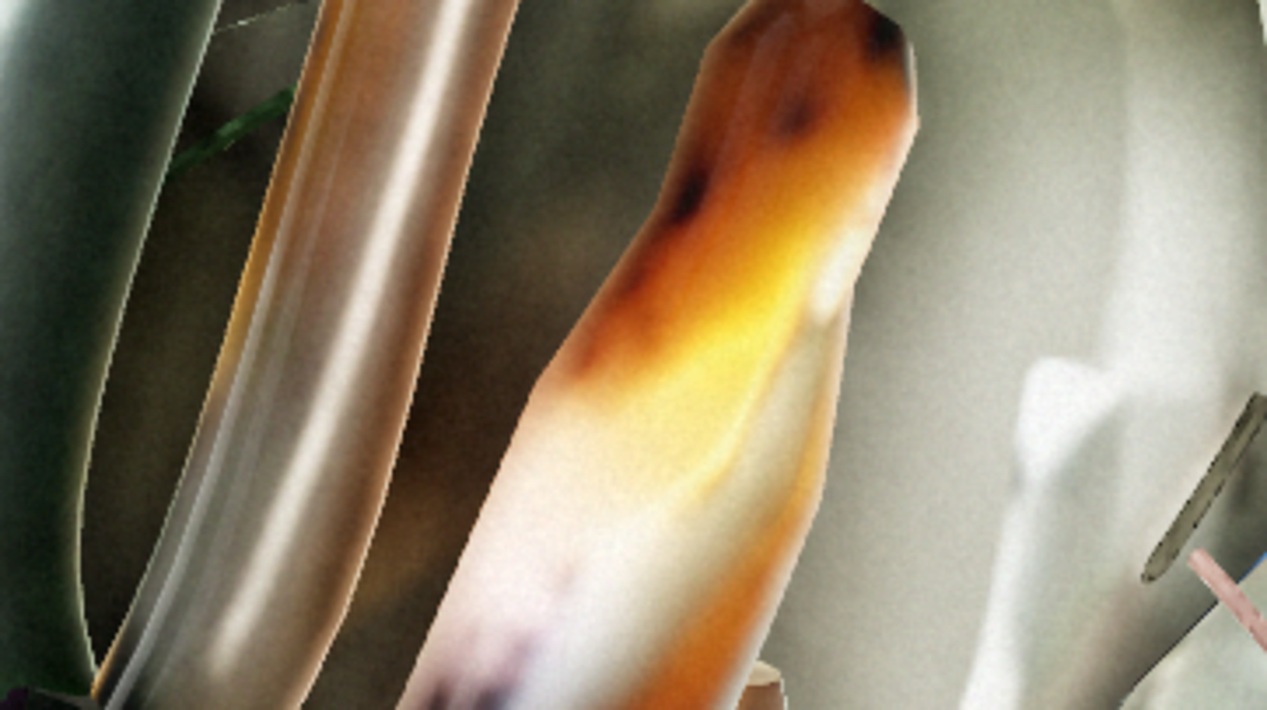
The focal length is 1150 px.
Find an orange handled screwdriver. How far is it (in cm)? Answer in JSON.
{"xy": [782, 204], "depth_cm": 10.3}
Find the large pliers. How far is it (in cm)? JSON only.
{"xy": [40, 169], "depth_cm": 9.7}
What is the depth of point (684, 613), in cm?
9.7
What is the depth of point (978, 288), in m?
0.127
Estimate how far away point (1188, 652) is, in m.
0.122
